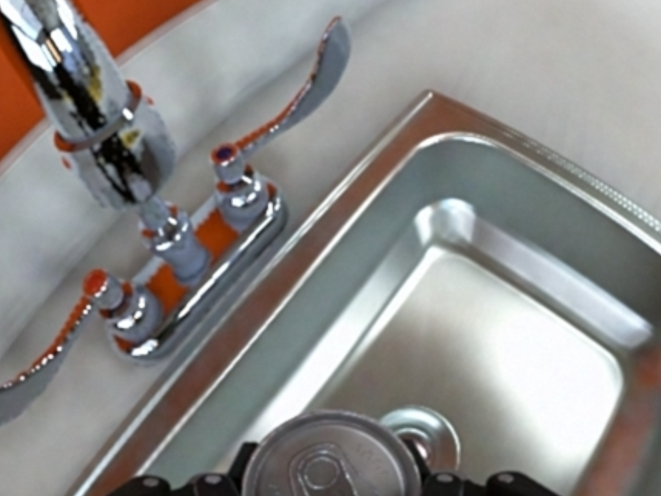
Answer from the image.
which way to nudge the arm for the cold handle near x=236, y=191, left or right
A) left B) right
A
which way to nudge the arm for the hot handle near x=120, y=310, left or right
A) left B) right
A
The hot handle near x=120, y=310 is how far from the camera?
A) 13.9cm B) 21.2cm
B
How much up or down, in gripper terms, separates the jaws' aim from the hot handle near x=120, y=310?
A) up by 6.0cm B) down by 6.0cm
A
